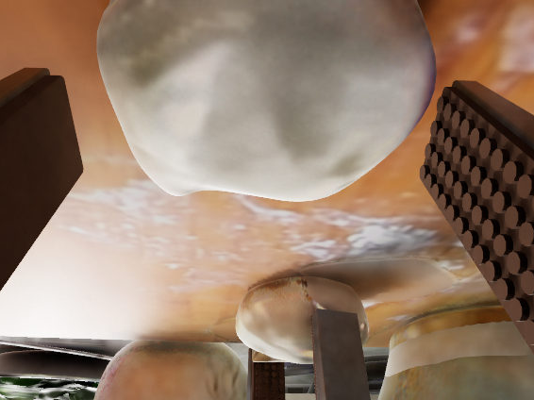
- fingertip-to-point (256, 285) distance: 5.7 inches
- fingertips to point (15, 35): 2.1 inches
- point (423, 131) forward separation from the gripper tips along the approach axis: 0.8 inches
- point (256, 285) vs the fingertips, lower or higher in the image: lower
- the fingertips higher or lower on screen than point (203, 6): lower
